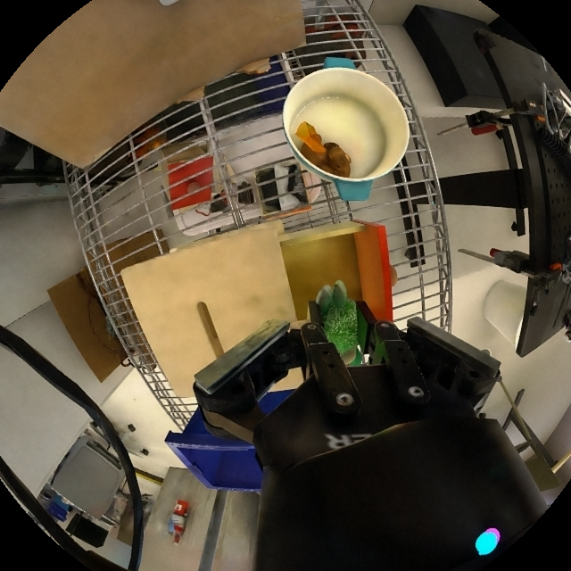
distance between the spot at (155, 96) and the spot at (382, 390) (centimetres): 36
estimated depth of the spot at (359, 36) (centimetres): 56
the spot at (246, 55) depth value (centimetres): 19
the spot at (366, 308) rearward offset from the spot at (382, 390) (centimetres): 7
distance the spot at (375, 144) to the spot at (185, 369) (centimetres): 33
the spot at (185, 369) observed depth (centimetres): 21
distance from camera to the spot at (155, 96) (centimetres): 20
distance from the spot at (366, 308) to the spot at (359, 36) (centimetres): 117
